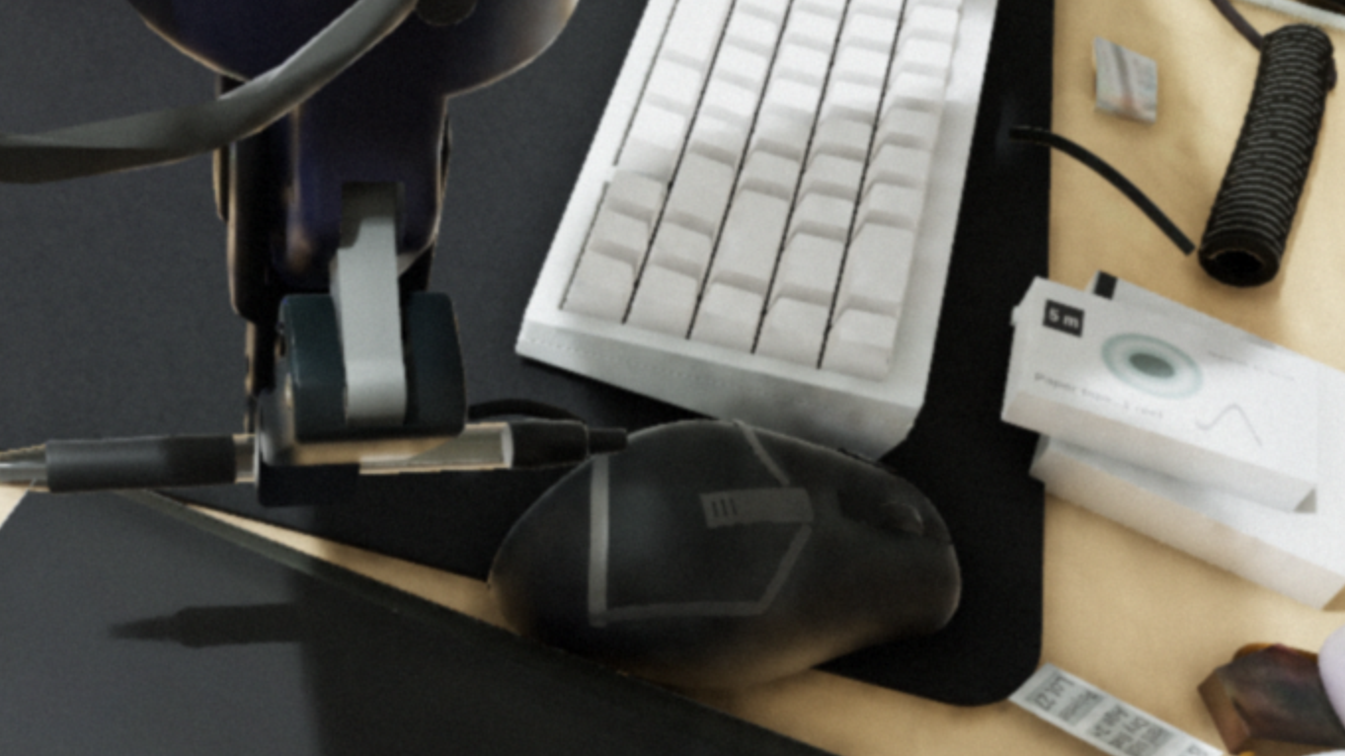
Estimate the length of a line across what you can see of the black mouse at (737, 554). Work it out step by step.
Actual size: about 12.8 cm
Opposite edges: (497, 554), (955, 554)
Size in pixels = 955 - 497 = 458 px
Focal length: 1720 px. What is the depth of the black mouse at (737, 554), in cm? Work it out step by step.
Depth = focal length * actual size / size in pixels = 1720 * 12.8 / 458 = 48.1 cm
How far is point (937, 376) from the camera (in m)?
0.538
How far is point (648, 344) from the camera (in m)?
0.491
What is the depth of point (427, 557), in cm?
46.7
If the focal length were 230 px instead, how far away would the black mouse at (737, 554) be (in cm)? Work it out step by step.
Depth = focal length * actual size / size in pixels = 230 * 12.8 / 458 = 6.4 cm
